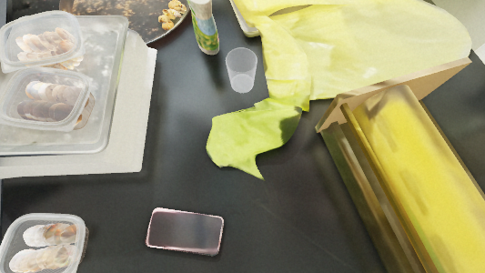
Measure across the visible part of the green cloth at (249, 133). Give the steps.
Real span ~ 18.8 cm
Opposite edges: (213, 122), (283, 144)
Span in pixels = sqrt((283 - 213)**2 + (144 - 122)**2) = 73 px
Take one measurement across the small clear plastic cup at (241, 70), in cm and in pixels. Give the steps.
Real span ~ 6.5 cm
Opposite edges: (227, 70), (255, 70)
Span in pixels = 255 - 227 = 28 px
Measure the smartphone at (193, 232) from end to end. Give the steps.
Real span ~ 15.5 cm
Opposite edges: (149, 226), (220, 236)
Span in pixels = sqrt((220 - 149)**2 + (236 - 226)**2) = 72 px
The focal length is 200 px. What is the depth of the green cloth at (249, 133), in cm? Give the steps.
Depth = focal length * real span / span in pixels = 200 * 18.8 / 73 = 51.5 cm
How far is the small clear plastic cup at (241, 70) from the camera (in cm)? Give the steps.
Depth = focal length * real span / span in pixels = 200 * 6.5 / 28 = 46.4 cm
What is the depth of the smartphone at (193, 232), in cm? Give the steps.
Depth = focal length * real span / span in pixels = 200 * 15.5 / 72 = 43.1 cm
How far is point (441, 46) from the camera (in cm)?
59.8
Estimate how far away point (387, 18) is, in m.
0.603
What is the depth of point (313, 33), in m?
0.575
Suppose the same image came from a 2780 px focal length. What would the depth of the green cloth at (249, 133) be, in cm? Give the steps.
Depth = focal length * real span / span in pixels = 2780 * 18.8 / 73 = 715.9 cm
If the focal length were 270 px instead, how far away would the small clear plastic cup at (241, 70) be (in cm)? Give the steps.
Depth = focal length * real span / span in pixels = 270 * 6.5 / 28 = 62.7 cm
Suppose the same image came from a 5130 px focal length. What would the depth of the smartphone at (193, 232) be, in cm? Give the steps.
Depth = focal length * real span / span in pixels = 5130 * 15.5 / 72 = 1104.4 cm
